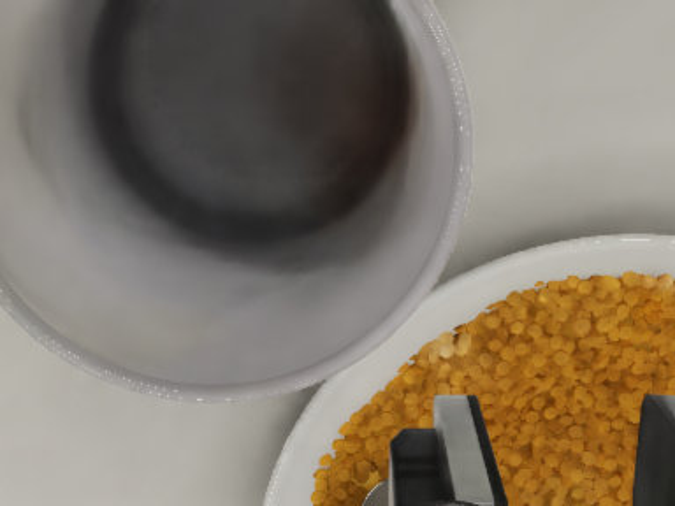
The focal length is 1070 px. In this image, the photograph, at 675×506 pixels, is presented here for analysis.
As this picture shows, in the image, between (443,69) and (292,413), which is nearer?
(443,69)

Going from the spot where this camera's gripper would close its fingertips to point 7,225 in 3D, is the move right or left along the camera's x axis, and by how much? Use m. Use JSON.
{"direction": "left", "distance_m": 0.092}

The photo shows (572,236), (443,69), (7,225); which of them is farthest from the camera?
(572,236)

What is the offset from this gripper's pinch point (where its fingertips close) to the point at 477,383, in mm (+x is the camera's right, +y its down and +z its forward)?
(3, 3, 112)

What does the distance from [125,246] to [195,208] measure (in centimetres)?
4.0

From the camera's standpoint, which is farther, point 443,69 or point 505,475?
point 505,475

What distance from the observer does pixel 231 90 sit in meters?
0.265

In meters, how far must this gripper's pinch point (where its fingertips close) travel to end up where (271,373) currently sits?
0.051

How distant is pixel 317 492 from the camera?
28.7cm

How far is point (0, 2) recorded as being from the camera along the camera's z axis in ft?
0.573

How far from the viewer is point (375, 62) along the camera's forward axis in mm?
263

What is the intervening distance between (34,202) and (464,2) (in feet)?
0.395

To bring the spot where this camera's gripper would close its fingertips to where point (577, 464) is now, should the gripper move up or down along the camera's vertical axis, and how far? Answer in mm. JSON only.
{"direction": "down", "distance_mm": 27}

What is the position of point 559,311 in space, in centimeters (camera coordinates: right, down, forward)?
(5.7, 1.5, 27.1)

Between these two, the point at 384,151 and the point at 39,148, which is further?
the point at 384,151

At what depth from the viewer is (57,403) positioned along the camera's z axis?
296 millimetres

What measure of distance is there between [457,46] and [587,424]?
0.106 metres

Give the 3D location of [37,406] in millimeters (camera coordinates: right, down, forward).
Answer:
(-82, 42, 296)

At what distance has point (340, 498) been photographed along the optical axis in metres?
0.288

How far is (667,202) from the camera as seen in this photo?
28.0cm

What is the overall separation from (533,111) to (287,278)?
3.26 inches

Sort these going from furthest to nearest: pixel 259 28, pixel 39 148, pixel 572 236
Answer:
pixel 572 236
pixel 259 28
pixel 39 148

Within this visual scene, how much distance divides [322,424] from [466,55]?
0.335 feet

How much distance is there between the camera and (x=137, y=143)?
0.880ft

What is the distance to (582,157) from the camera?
0.277m

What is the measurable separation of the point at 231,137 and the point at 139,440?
0.091 m

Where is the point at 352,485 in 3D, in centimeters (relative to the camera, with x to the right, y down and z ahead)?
(0.4, 6.3, 28.6)
